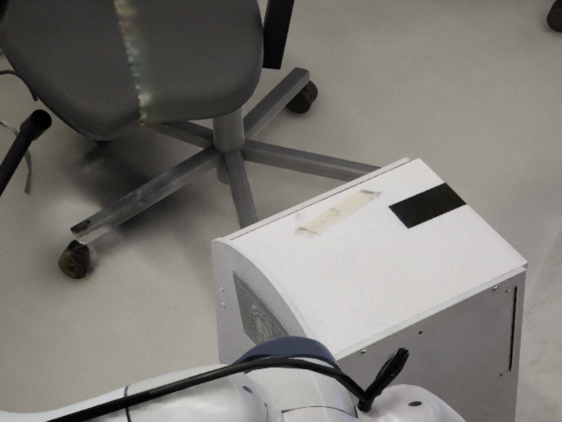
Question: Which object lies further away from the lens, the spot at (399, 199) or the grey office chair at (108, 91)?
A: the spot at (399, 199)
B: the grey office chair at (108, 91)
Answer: B: the grey office chair at (108, 91)

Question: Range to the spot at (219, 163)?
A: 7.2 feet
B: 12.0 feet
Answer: B: 12.0 feet

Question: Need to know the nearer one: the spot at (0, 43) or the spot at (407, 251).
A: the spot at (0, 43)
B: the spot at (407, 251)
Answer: B: the spot at (407, 251)

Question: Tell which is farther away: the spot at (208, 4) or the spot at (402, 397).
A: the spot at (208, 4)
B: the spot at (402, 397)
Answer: A: the spot at (208, 4)

